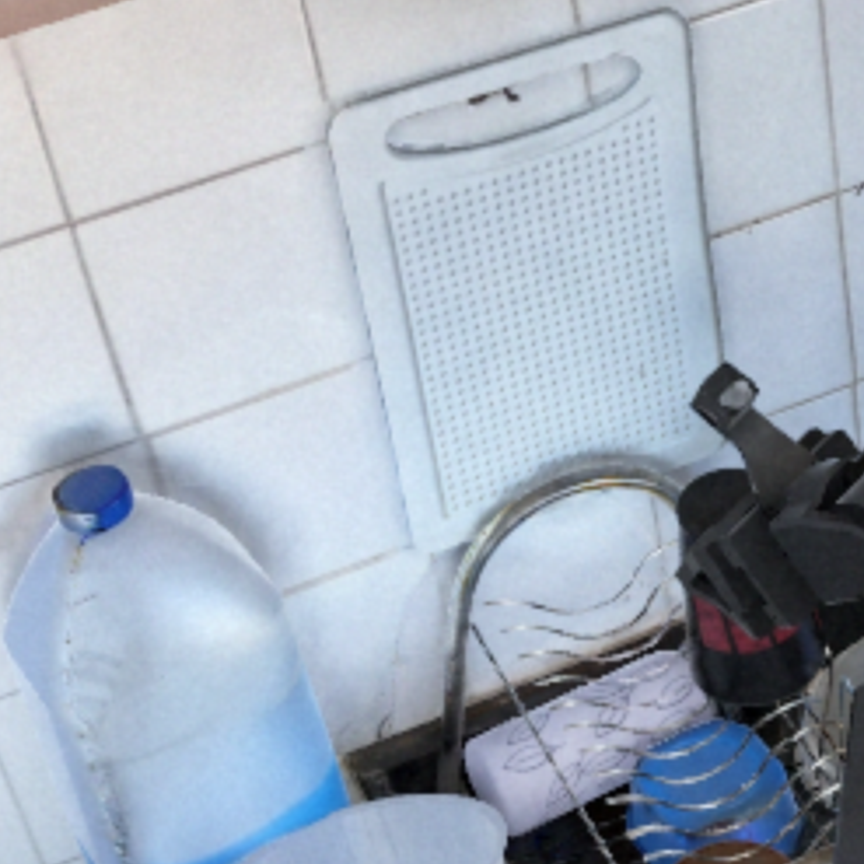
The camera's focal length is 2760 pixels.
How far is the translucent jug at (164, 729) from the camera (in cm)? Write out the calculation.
Real size ≈ 16.2 cm
Edges: (49, 772), (307, 678)
Apparent size = √((307 - 49)² + (772 - 678)²) = 275 px
Distance = focal length · real size / apparent size = 2760 · 16.2 / 275 = 162.6 cm
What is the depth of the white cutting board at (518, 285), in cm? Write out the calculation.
Real size ≈ 22.3 cm
Edges: (364, 318), (709, 246)
Apparent size = √((709 - 364)² + (318 - 246)²) = 352 px
Distance = focal length · real size / apparent size = 2760 · 22.3 / 352 = 174.9 cm
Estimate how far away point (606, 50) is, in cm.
158.7
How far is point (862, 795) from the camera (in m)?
1.269
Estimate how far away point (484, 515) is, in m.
1.760
